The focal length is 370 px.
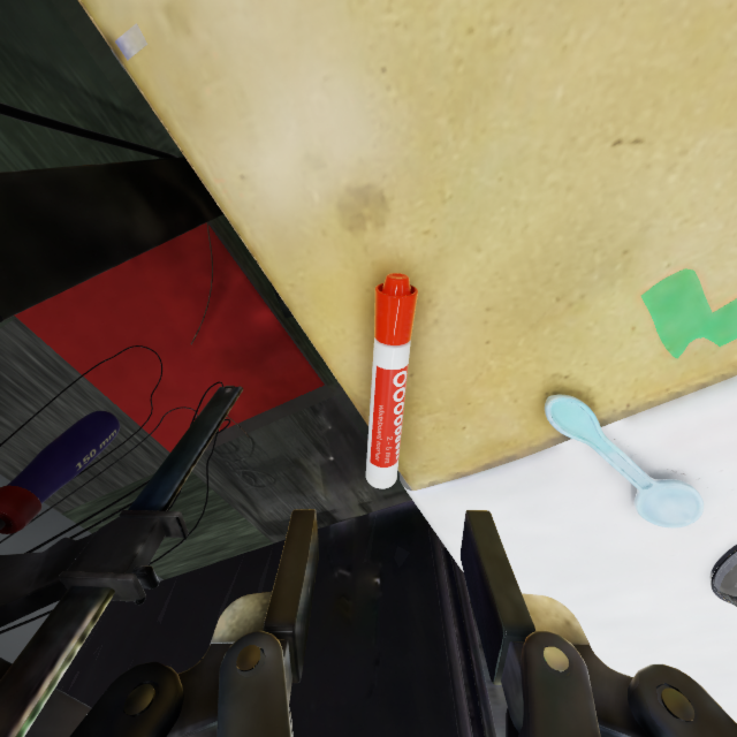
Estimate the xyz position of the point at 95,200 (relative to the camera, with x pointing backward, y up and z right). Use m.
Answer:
(-0.320, 0.146, -0.238)

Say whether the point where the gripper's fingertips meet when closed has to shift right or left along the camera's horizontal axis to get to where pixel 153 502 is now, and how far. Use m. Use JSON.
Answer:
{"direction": "left", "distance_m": 0.121}

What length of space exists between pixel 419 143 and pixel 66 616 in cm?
22.8

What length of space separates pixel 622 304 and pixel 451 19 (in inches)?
5.19

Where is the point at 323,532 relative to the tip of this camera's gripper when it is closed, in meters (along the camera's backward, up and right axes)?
(-1.123, -0.504, -0.161)

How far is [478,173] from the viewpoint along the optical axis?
139mm

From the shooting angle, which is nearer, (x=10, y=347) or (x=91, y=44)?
(x=91, y=44)

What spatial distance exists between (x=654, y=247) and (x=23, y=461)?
1.744 meters

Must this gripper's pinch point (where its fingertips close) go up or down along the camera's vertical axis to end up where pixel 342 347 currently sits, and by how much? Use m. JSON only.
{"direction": "up", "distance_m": 0.063}

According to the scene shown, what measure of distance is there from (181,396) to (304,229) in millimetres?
1105

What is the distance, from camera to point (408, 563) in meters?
1.056

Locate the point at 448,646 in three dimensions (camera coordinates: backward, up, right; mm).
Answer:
(-801, -607, 175)

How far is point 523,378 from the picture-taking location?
19.0 centimetres

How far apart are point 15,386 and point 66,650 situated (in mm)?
1333

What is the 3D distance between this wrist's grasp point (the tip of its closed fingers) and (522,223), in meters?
0.127

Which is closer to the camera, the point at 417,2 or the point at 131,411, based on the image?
the point at 417,2

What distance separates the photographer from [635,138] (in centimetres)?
13.3

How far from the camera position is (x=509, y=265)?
15.8 centimetres

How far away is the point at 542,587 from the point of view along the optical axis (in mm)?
299

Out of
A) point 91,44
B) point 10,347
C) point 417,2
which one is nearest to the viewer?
point 417,2

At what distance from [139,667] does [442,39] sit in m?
0.184

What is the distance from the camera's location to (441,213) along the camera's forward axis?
0.147 meters

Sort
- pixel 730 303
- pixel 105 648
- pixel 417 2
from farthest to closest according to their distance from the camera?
pixel 105 648 → pixel 730 303 → pixel 417 2

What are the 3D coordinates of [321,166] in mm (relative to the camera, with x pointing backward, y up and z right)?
(-138, 76, -18)

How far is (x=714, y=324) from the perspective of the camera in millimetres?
173

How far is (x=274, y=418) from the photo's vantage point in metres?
1.152

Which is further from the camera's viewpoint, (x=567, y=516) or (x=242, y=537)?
(x=242, y=537)
